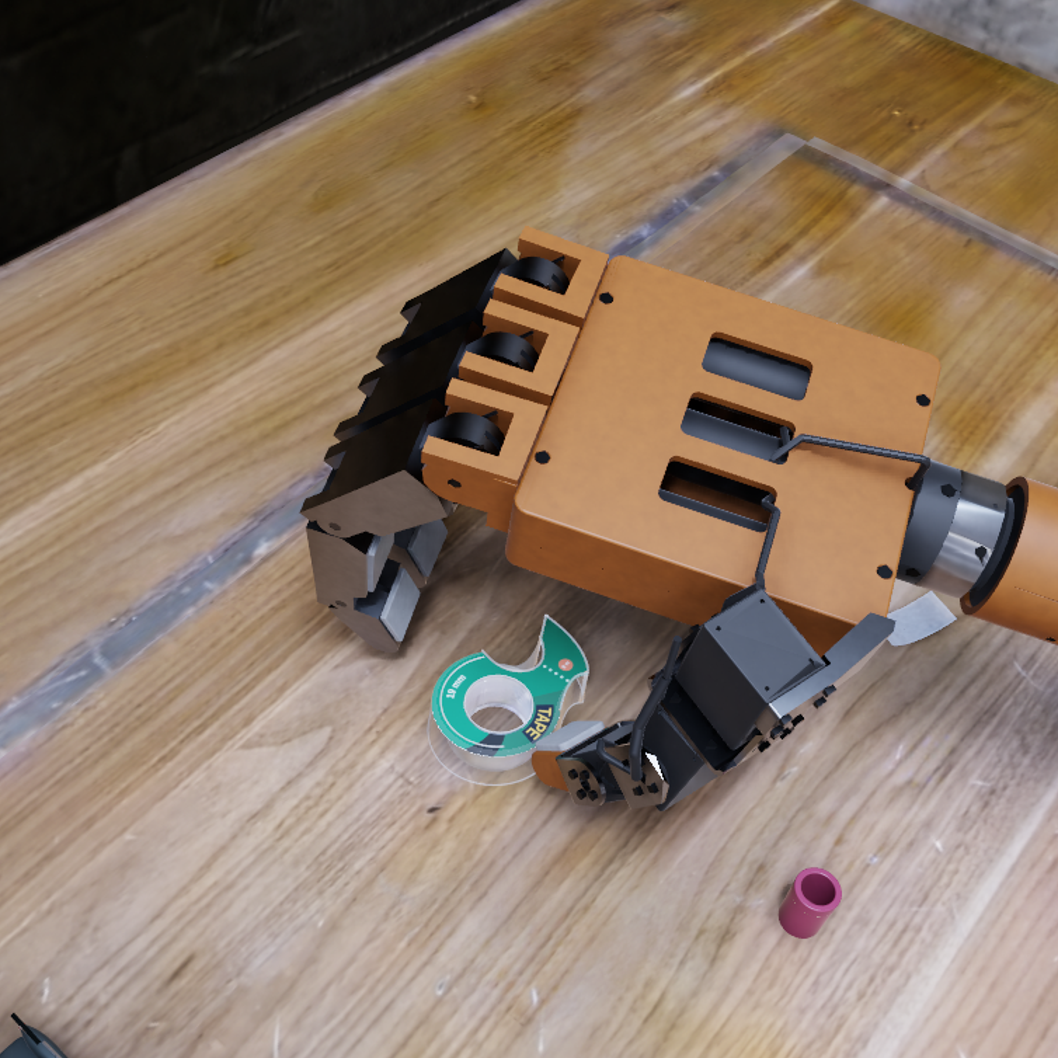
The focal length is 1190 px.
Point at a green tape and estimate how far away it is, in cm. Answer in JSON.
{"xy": [504, 758], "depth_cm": 49.1}
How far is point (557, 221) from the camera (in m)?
0.76
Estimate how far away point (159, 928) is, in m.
0.46
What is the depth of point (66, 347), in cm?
65.9
